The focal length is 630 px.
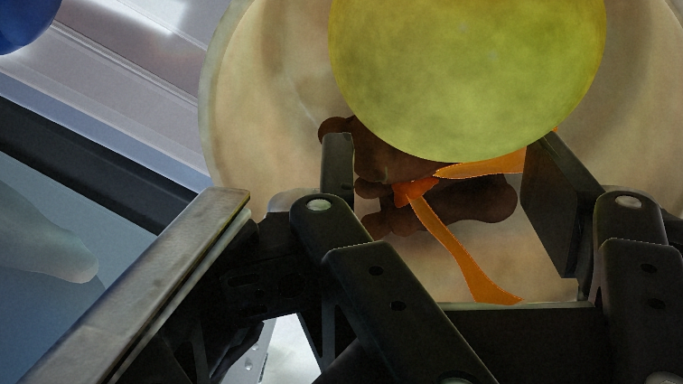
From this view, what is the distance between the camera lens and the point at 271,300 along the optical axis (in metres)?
0.123

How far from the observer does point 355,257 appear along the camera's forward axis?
101 millimetres

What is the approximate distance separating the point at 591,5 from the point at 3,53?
16.1 centimetres

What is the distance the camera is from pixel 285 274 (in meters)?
0.122

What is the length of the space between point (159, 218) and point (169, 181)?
0.076ft

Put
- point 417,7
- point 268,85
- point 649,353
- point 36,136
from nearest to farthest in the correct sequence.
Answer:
point 649,353 < point 417,7 < point 268,85 < point 36,136

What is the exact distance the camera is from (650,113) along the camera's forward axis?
0.580ft

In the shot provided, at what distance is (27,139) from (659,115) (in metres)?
0.274

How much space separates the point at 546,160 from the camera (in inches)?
6.00

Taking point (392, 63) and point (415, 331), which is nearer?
point (415, 331)

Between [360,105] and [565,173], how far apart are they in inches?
1.94

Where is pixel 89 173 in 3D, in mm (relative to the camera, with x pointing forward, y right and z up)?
(315, -126, 9)

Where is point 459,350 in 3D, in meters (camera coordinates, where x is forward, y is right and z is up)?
(0.082, 0.015, -0.021)

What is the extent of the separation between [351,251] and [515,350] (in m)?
0.029

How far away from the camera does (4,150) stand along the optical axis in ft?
1.024

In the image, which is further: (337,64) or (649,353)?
(337,64)

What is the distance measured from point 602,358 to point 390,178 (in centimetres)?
10.6

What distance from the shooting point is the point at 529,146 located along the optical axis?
165 millimetres

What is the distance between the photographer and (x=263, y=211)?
0.185 meters

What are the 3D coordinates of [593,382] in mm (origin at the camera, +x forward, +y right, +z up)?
(85, 34, -26)

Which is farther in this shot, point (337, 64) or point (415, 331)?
point (337, 64)

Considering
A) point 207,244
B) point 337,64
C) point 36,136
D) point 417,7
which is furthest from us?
point 36,136

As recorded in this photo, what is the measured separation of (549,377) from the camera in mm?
86
